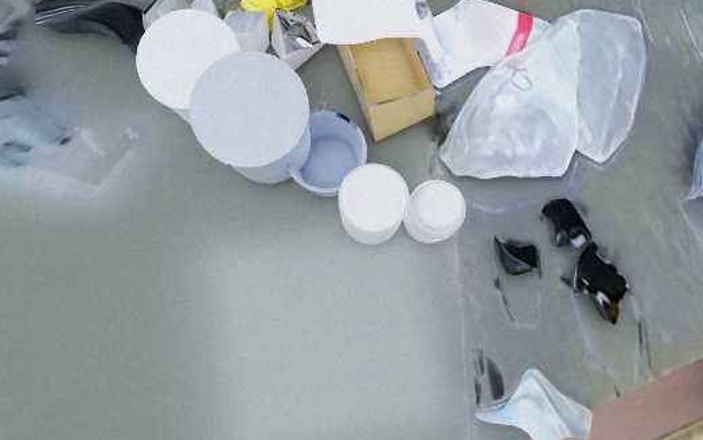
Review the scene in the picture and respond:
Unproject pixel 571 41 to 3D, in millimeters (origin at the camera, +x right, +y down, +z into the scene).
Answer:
(370, -300, 1152)

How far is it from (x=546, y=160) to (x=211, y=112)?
533 millimetres

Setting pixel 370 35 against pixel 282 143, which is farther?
pixel 370 35

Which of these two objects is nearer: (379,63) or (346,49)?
(346,49)

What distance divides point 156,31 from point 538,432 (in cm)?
78.1

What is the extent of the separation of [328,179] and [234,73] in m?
0.257

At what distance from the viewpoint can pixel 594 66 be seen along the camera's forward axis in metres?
1.146

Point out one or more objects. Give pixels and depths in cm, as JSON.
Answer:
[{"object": "translucent plastic bag", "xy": [586, 58], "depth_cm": 114.8}, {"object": "open tan carton", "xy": [409, 96], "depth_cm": 105.7}, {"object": "white cylindrical container", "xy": [363, 203], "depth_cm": 92.7}]

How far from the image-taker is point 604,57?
1.149 m

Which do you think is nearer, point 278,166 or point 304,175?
point 278,166

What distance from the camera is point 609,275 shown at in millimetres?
1080

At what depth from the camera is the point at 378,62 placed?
1.152 m

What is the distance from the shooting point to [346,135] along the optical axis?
1.094 meters

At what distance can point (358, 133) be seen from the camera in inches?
40.18

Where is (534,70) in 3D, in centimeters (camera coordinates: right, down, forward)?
(30.1, -24.6, 113.4)

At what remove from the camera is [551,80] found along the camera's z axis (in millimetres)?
1133

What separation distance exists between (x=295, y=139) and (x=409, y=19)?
289 millimetres

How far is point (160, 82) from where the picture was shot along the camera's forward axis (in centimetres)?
94.4
